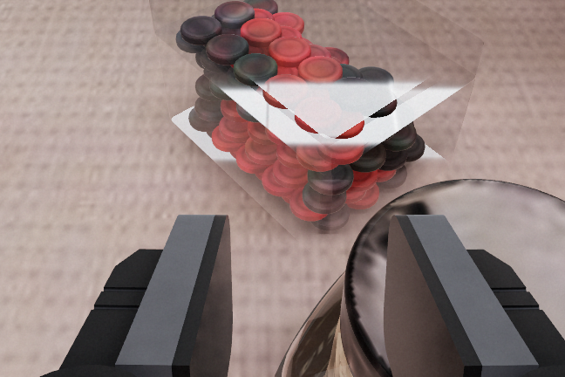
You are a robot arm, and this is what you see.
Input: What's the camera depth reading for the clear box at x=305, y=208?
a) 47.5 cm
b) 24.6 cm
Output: b
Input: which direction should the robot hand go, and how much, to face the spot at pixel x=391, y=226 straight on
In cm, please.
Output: 1.1 cm to the right and 0.8 cm up
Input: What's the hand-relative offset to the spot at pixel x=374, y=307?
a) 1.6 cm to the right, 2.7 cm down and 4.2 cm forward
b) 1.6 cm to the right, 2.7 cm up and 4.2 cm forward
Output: a
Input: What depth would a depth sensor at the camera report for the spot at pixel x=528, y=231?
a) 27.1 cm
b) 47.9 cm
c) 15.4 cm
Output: c
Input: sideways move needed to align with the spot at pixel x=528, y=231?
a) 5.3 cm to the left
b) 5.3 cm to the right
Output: b
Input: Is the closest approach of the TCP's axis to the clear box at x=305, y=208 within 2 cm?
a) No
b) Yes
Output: a
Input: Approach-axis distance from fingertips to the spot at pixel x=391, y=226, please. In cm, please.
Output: 0.6 cm
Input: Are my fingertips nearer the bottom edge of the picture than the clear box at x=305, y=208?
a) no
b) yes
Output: b
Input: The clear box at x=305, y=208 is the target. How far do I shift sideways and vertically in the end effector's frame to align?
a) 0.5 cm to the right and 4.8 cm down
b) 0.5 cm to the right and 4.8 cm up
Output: a
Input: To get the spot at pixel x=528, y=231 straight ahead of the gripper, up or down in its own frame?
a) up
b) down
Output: b
